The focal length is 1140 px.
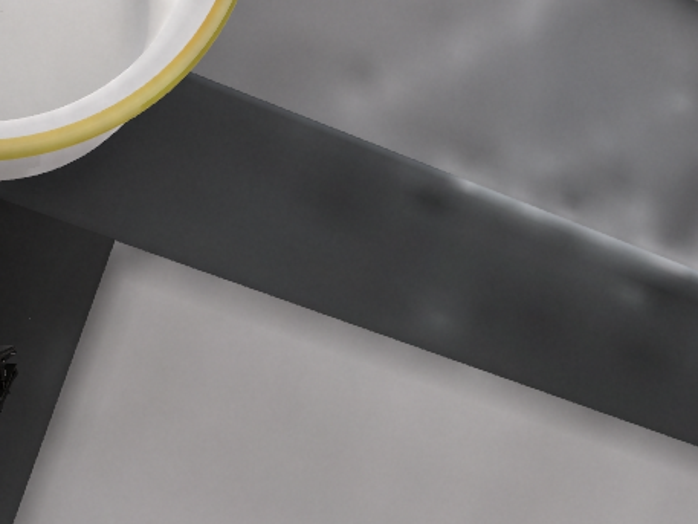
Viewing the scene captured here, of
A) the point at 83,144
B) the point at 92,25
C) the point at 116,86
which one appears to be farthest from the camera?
the point at 92,25

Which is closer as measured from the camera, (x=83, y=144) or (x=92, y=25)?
(x=83, y=144)

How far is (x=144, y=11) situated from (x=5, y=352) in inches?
4.94

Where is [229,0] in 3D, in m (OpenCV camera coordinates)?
(-0.021, -0.047, 0.203)

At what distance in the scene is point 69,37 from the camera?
27.9cm

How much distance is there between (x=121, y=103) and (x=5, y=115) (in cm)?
8.8

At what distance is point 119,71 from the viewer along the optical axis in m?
0.281

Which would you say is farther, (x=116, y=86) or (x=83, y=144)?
(x=83, y=144)

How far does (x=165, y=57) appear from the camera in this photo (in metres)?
0.202

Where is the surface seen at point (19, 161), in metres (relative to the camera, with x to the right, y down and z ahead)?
(-0.068, -0.021, 0.234)

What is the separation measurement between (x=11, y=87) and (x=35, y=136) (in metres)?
0.089

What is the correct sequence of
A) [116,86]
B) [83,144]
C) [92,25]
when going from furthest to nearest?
[92,25] → [83,144] → [116,86]

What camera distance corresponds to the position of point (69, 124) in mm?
195

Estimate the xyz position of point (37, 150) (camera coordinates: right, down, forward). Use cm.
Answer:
(-5.3, -1.9, 19.3)

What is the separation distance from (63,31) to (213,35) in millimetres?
91

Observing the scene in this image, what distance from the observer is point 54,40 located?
278mm

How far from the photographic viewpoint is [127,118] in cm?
19.7

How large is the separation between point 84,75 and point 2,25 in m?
0.023

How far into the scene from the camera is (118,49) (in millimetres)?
282

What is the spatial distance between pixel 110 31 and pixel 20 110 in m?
0.030

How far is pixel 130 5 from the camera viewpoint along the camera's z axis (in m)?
0.283

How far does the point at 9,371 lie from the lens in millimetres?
185
